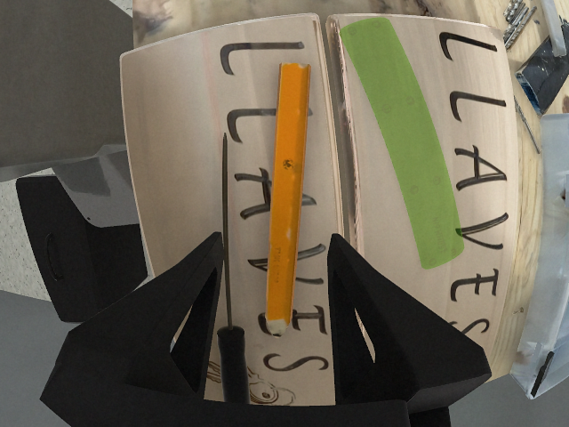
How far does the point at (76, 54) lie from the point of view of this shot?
17.1 cm
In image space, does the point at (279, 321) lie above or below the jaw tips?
below
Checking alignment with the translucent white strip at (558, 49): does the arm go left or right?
right
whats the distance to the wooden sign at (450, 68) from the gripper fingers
14.8 cm
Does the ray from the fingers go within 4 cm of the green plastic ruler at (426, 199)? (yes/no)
no
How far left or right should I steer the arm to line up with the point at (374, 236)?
right: 5.7 cm
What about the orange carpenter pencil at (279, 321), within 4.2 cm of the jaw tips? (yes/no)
no
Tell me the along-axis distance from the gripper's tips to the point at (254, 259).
3.2 cm
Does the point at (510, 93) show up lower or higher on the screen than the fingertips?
higher
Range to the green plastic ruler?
15.9 cm
